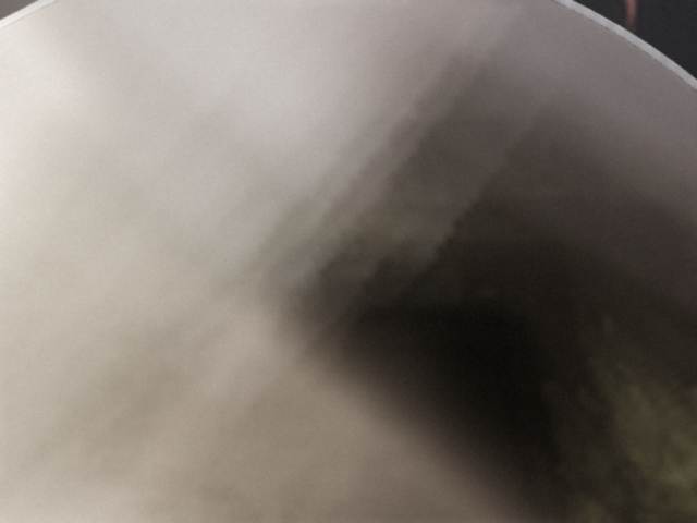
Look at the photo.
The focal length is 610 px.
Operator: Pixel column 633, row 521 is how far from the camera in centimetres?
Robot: 3.6 cm
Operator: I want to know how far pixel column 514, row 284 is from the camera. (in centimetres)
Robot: 4.0 cm
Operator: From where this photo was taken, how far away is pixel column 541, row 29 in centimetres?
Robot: 4.5 cm
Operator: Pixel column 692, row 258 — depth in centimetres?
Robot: 4.0 cm
